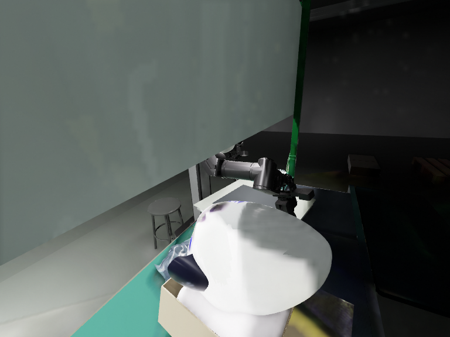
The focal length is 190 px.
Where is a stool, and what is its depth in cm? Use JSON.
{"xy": [163, 203], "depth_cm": 171.0}
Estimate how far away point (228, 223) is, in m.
0.492
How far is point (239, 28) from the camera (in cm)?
49.0
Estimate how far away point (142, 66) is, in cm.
26.2
